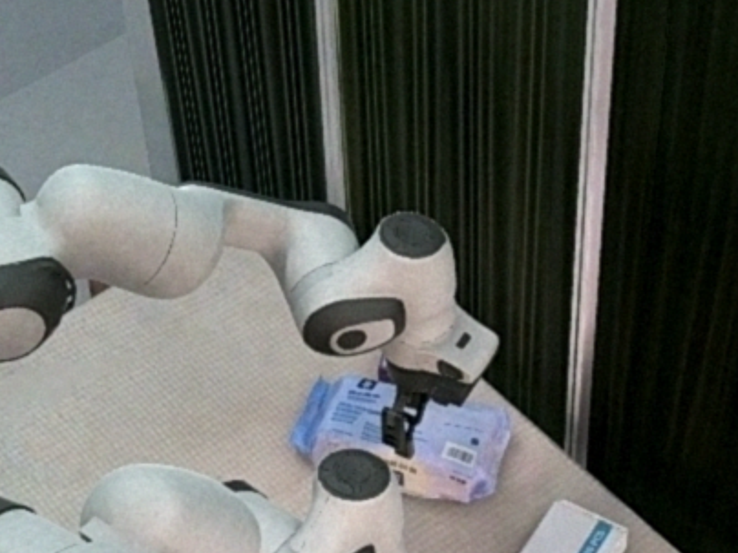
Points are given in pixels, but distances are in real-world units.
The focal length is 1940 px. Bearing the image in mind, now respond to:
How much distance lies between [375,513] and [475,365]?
0.329 meters

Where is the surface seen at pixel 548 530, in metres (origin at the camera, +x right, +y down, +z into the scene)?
(0.210, 0.297, 2.266)

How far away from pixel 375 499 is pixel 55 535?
40.8cm

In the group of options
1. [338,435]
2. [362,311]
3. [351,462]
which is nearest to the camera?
[351,462]

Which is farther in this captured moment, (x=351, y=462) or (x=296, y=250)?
(x=296, y=250)

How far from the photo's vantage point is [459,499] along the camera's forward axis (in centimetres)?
233.4

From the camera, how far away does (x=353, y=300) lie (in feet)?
6.592

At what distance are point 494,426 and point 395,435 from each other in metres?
0.215

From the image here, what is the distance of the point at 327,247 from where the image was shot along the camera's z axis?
205.2cm

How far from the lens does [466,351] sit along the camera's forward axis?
209.9 centimetres

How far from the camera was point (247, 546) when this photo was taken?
5.227ft

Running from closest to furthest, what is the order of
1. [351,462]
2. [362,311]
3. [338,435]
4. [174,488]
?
[174,488], [351,462], [362,311], [338,435]

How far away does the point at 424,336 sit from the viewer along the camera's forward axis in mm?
2081

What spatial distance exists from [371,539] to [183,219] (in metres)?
0.353

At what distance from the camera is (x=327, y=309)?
200.7 cm

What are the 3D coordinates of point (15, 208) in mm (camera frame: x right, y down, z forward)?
(-331, -63, 1838)

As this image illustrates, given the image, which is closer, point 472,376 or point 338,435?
point 472,376

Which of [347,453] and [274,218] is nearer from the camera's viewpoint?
[347,453]

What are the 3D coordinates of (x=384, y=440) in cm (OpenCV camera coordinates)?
(1.8, 18.6, 219.5)

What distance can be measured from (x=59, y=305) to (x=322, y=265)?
0.338m

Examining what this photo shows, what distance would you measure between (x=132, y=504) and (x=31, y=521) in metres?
0.076

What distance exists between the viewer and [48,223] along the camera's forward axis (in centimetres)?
181.4

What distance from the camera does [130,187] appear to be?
183.8cm
